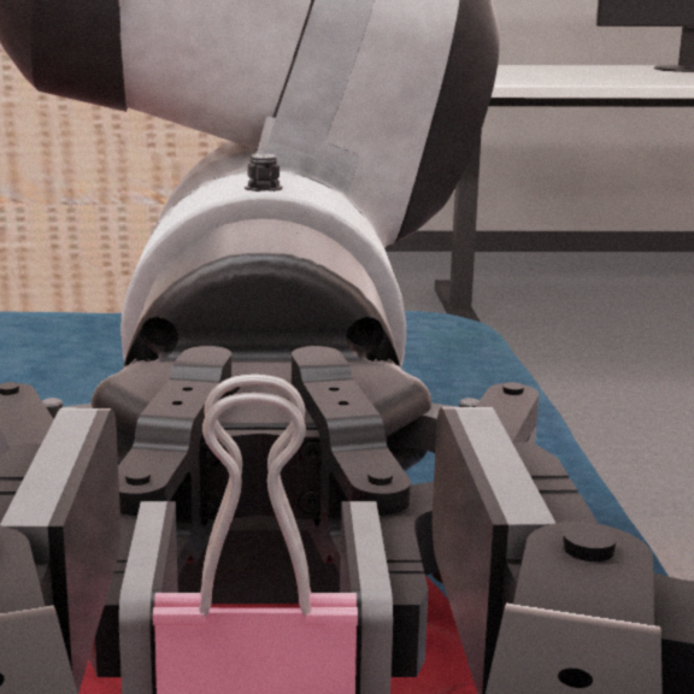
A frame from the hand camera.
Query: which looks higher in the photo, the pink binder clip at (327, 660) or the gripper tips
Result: The gripper tips.
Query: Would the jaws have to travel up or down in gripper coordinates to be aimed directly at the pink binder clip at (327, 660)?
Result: down
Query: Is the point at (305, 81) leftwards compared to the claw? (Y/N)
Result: N.
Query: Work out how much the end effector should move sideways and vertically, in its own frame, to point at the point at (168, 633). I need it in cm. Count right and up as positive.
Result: (-1.7, -3.5)
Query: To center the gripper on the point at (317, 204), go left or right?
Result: right
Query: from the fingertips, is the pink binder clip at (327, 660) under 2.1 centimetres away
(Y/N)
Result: N.
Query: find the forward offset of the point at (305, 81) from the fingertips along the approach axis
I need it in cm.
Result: 25.1
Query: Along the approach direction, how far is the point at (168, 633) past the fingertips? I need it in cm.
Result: 2.1
